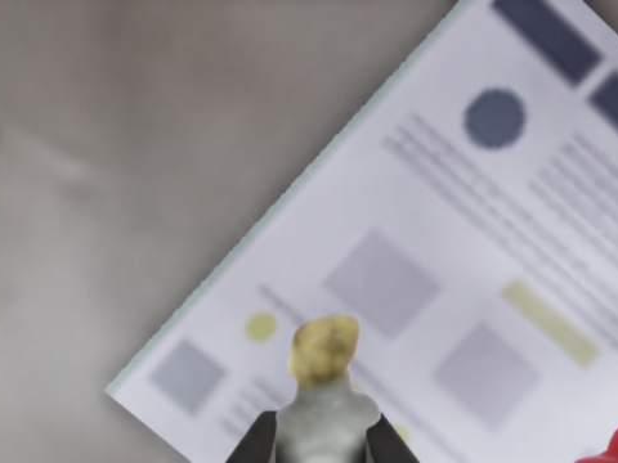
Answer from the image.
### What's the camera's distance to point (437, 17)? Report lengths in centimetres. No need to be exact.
14 centimetres

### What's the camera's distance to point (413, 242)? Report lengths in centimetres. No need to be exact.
14 centimetres

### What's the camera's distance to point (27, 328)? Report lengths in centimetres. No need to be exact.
15 centimetres

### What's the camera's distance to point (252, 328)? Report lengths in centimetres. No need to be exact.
15 centimetres

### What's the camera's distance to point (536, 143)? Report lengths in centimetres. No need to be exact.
14 centimetres

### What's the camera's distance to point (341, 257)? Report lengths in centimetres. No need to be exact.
14 centimetres

